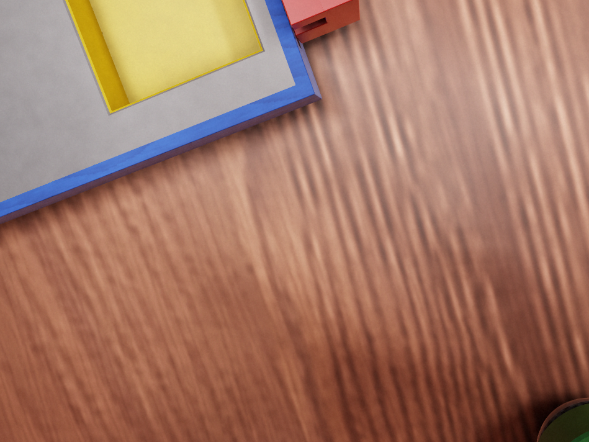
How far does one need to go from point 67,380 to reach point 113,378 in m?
0.02

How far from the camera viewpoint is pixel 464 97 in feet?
0.56

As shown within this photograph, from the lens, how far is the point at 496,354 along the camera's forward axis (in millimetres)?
182

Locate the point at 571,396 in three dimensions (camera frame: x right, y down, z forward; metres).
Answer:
(0.087, 0.055, 0.181)

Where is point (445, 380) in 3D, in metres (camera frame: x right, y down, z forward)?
(0.048, 0.051, 0.185)

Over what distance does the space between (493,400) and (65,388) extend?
0.15 metres

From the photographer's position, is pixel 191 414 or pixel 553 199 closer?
pixel 553 199

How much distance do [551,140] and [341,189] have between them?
0.06 m

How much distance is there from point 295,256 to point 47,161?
0.08 m

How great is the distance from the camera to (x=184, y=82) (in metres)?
0.15

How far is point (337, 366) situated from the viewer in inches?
7.43

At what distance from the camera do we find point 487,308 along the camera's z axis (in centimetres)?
18.0

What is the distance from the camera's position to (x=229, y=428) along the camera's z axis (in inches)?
7.76

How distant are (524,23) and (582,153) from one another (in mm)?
42

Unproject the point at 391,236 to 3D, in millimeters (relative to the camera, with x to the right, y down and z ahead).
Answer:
(30, 5, 180)

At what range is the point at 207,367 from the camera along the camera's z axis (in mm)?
195

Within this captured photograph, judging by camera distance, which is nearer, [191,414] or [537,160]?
[537,160]

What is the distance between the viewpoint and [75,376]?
0.661ft

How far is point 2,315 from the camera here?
20.1cm

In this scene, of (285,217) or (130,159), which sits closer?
(130,159)
